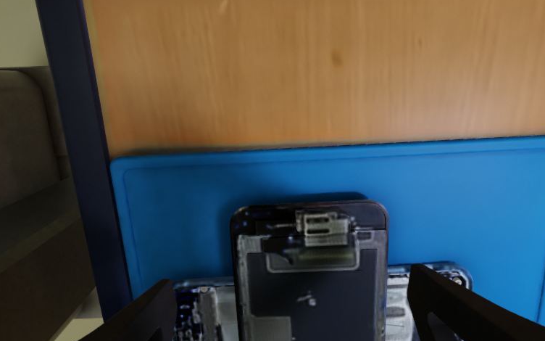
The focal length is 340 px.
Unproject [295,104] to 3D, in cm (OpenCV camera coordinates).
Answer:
(0.9, -2.7, 13.6)

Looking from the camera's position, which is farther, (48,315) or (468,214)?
(48,315)

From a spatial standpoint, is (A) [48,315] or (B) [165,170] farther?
(A) [48,315]

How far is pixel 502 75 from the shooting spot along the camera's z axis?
133mm

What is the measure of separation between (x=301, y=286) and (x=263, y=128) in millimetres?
68

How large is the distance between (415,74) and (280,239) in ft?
0.277

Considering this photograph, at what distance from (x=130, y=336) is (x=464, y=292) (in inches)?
3.24

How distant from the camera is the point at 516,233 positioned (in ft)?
0.482

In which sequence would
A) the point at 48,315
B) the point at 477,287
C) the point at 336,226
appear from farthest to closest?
the point at 48,315
the point at 477,287
the point at 336,226

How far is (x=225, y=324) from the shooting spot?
0.515 feet

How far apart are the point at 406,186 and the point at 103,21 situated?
0.447 feet

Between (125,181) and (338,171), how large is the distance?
89 millimetres

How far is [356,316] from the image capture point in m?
0.145

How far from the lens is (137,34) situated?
12.9 cm

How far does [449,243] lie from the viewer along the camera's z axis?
0.486 ft

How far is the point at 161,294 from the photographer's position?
0.102m

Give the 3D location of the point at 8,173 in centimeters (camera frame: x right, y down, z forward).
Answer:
(-39.8, 0.4, 51.1)

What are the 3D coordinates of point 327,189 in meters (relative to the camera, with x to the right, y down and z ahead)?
(0.023, 0.008, 0.142)

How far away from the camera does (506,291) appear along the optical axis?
154 mm

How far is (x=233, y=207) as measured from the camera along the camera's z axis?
5.67 inches

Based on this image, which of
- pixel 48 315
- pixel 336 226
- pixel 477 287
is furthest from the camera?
pixel 48 315

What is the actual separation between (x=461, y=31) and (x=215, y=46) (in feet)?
0.309

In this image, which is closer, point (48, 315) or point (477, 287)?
point (477, 287)
